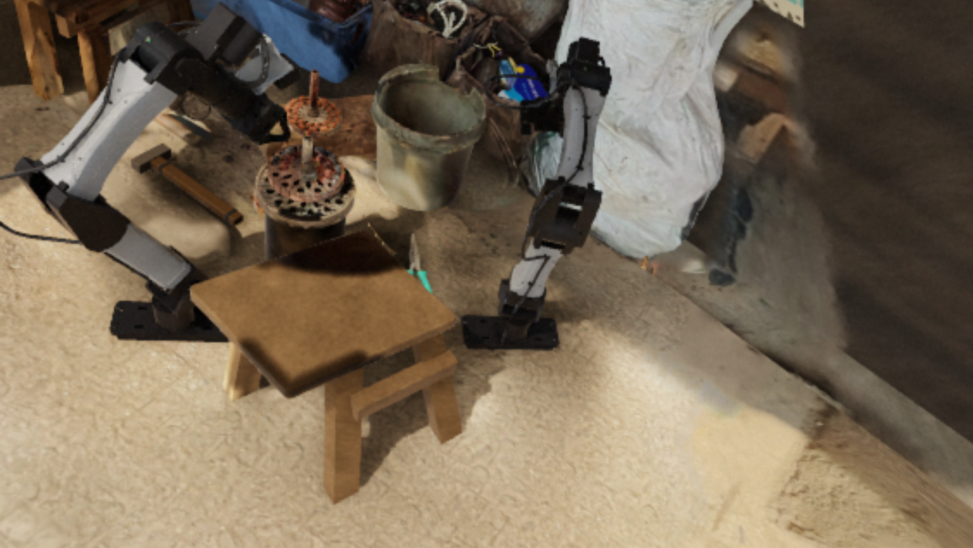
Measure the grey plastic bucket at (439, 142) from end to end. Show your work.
Physical size ≈ 31.7 cm
Edges: (428, 65), (428, 210)
Size in the image = 210 − 65 = 145 px
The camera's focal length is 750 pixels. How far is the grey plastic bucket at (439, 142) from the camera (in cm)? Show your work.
Depth = focal length × physical size ÷ size in the image = 750 × 31.7 ÷ 145 = 164.0 cm
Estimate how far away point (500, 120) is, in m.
1.778
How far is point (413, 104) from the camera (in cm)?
170.8
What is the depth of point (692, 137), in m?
1.684
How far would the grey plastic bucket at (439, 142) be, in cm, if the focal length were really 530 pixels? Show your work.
Depth = focal length × physical size ÷ size in the image = 530 × 31.7 ÷ 145 = 115.9 cm
